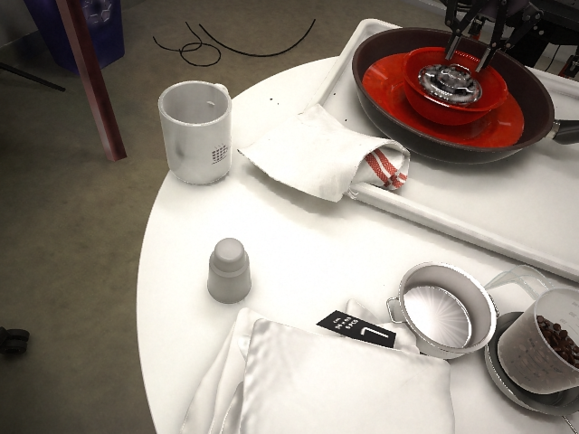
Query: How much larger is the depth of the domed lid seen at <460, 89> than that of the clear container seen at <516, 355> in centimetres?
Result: Approximately 22.0 centimeters.
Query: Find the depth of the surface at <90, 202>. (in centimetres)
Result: Approximately 136.3 centimeters.
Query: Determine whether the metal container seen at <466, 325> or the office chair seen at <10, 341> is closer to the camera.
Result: The metal container.
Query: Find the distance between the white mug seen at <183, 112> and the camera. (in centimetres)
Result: Approximately 51.9 centimeters.
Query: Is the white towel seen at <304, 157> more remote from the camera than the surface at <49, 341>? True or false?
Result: False.
